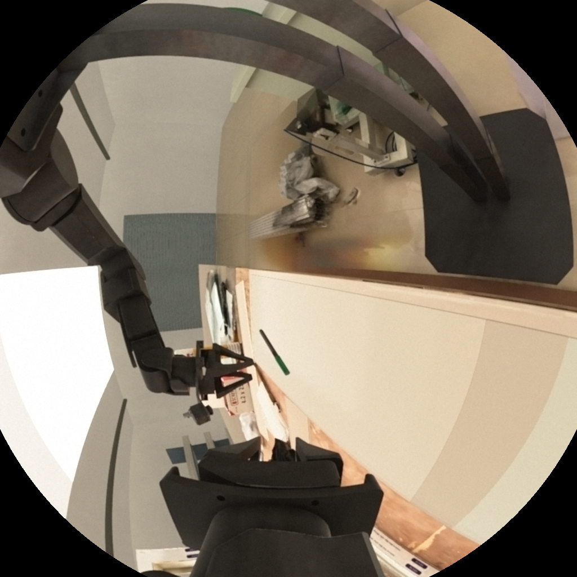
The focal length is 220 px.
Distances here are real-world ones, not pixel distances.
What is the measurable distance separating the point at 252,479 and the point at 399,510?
27.5cm

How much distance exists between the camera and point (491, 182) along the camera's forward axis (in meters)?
0.362

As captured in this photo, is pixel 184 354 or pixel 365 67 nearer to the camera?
pixel 365 67

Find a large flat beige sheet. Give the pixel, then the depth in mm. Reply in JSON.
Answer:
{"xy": [386, 390], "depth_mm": 197}

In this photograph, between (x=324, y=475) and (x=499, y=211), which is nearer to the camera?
(x=324, y=475)

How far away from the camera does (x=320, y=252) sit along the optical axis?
70.15 inches

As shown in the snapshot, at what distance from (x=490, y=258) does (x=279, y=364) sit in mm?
749

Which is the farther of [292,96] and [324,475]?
[292,96]

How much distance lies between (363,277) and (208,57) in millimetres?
1375

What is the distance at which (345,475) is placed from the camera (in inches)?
10.33

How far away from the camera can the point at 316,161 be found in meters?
1.597

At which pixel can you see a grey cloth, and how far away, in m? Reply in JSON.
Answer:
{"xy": [307, 164], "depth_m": 1.495}

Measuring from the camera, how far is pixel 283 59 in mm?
151

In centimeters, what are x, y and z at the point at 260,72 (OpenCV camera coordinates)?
(-17.6, -136.1, 91.6)

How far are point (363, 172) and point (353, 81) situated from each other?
1281mm

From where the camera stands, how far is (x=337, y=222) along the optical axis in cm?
156.0

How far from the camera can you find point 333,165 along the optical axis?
151.7 centimetres

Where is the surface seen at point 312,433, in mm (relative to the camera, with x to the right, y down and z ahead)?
(44, 268, 347)

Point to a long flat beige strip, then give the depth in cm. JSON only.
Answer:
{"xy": [241, 294], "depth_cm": 64.3}

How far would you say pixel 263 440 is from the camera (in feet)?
2.021
